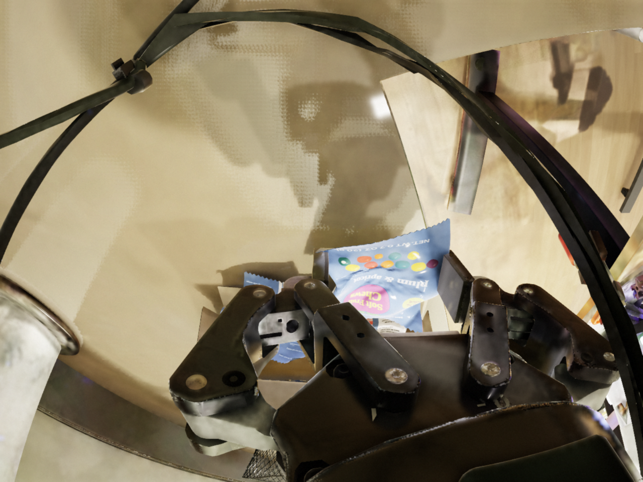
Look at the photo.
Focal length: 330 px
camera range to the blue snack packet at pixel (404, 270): 15.9 centimeters
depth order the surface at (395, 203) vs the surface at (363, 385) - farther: the surface at (395, 203)
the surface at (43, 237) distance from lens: 21.6 centimeters
